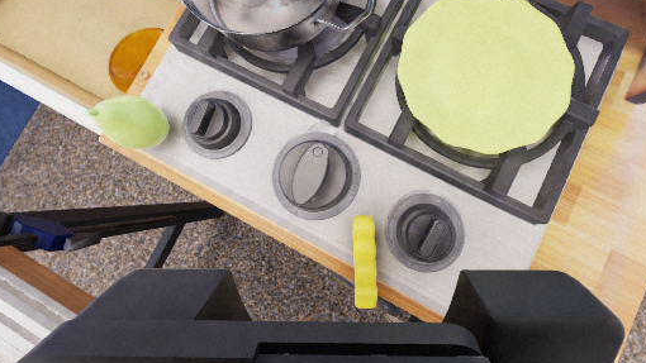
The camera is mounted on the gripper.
vertical end effector jog to the small green pear in wrist frame (inches; positive means up)	+4
the green plate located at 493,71 along-axis offset from the fingertips (inches)	2
hand-frame displacement to the stove knob located at 304,166 (inches; positive means right and up and forward)	[-1, +3, +2]
forward fingertip travel left to the small green pear (inches)	2
the green plate lateral position vs fingertips (inches; use signs: + is right)	+3
the spot at pixel 440,5 in-plane fingertip correction (inches; use signs: + is right and up)	[+2, +6]
